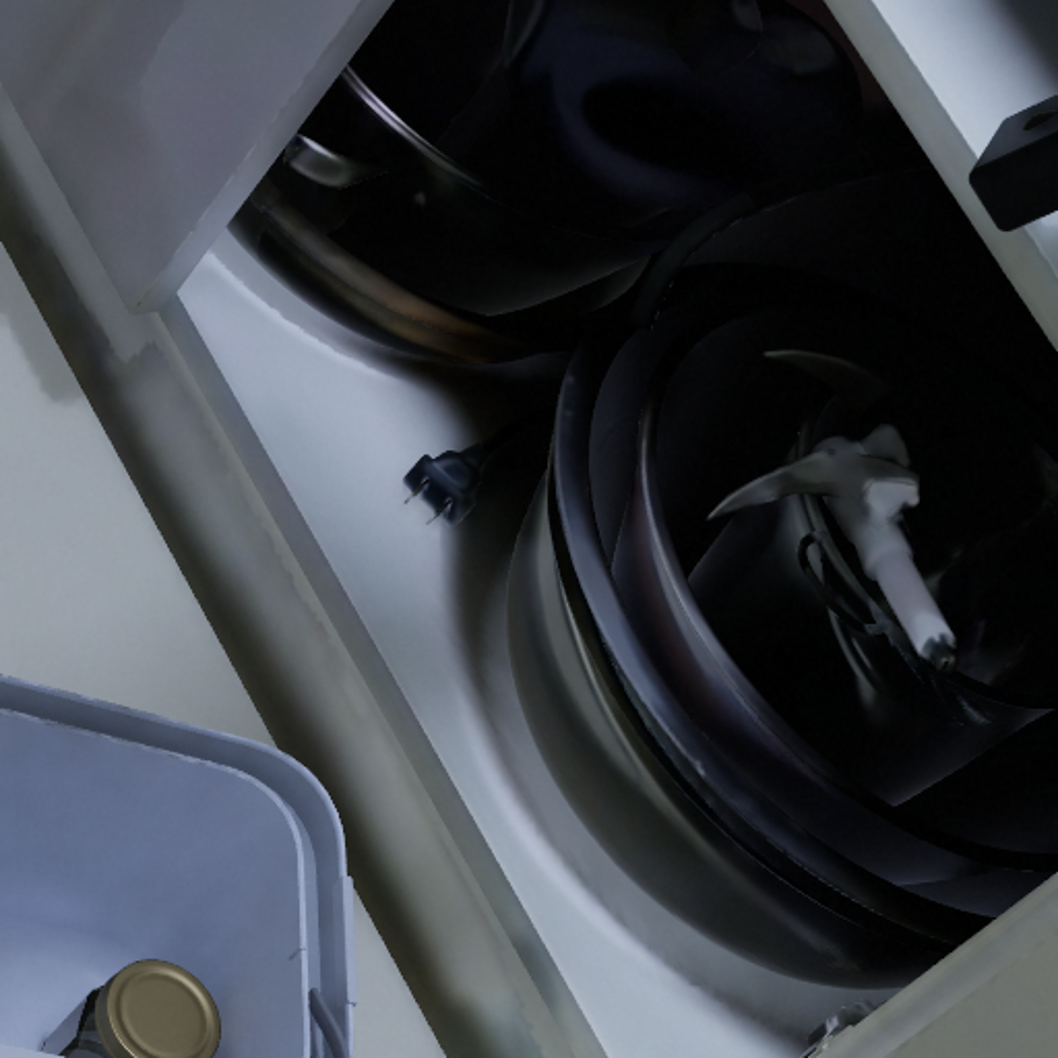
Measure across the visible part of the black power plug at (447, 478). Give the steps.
Actual size ~ 3.0 cm
Edges: (423, 454), (475, 506)
Size in pixels = sqrt((475 - 423)**2 + (506 - 454)**2) = 74 px
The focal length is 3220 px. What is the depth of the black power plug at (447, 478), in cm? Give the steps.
Distance from the camera = focal length * actual size / size in pixels = 3220 * 3.0 / 74 = 130.5 cm
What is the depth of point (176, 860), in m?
1.212
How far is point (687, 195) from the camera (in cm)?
132.7
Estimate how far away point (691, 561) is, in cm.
140.7
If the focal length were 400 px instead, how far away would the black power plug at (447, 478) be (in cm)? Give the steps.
Distance from the camera = focal length * actual size / size in pixels = 400 * 3.0 / 74 = 16.2 cm
